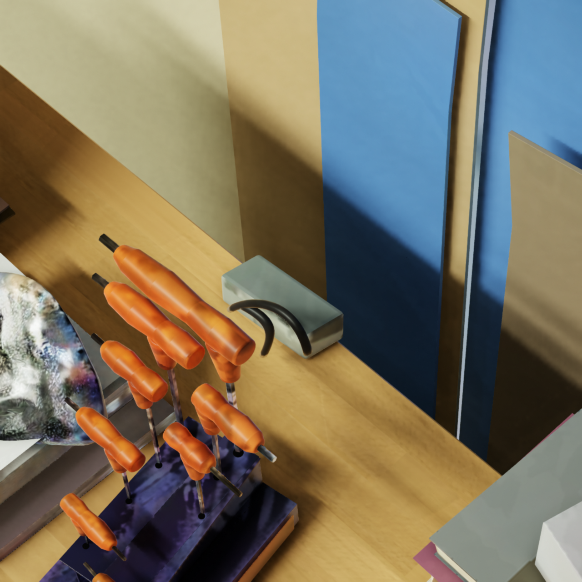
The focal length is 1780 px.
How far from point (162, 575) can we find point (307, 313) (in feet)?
0.941

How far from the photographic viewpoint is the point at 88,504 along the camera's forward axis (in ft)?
4.742

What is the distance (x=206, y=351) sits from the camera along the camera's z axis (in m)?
1.529

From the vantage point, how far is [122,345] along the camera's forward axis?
4.280 ft

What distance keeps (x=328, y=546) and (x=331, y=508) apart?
0.034m

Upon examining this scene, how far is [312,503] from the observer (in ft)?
4.720

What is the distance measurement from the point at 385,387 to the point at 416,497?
0.109 m

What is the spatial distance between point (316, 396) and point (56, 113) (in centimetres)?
40.8

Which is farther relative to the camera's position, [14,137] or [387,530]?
[14,137]

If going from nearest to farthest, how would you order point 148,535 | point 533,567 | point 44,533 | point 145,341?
1. point 533,567
2. point 148,535
3. point 44,533
4. point 145,341

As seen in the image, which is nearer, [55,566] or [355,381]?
[55,566]

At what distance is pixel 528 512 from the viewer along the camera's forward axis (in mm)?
1241

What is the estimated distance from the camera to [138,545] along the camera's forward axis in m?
1.336

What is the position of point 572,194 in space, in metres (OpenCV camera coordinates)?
(0.255, -0.088, 1.610)

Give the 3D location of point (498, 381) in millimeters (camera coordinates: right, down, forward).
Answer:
(226, 99, 1942)

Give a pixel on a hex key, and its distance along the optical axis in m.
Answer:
(194, 459), 1.268 m

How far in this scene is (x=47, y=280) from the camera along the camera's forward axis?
1.580m

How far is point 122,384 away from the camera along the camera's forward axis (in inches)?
56.20
